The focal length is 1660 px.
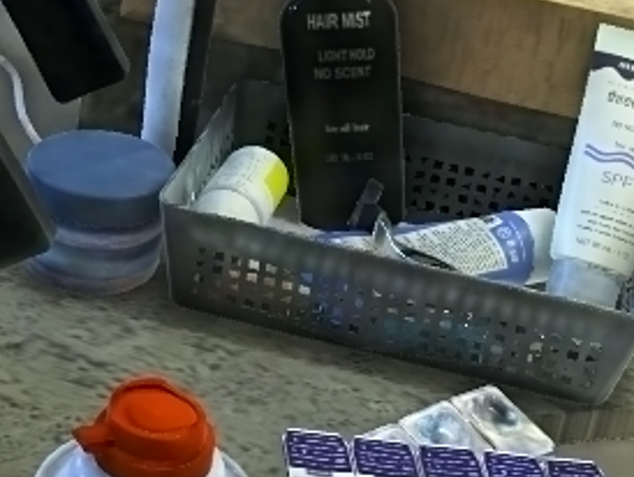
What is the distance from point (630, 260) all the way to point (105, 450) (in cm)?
41.2

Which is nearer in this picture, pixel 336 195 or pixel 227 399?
pixel 227 399

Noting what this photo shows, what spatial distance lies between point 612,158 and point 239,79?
0.662 ft

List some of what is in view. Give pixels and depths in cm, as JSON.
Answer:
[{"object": "electric toothbrush", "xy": [165, 86], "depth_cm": 81.5}, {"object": "white tube", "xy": [595, 204], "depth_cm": 79.9}, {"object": "black bottle", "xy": [343, 47], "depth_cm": 82.1}, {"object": "grey container", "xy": [618, 339], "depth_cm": 73.4}]

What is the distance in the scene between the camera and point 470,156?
0.868 metres

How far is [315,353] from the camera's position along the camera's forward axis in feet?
2.518

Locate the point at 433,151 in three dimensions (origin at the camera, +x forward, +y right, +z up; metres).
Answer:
(0.871, 0.061, 0.046)

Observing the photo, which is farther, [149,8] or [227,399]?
[149,8]

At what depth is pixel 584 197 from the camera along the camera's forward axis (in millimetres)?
802

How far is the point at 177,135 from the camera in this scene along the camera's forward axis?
0.828 metres

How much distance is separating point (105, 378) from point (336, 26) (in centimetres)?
21.5

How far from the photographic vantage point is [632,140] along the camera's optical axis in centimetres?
80.4

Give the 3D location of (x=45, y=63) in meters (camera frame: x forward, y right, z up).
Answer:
(0.446, -0.073, 0.047)

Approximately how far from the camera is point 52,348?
2.423 feet

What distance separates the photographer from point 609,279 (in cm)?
79.5

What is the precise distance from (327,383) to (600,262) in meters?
0.147

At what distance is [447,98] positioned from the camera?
0.861 meters
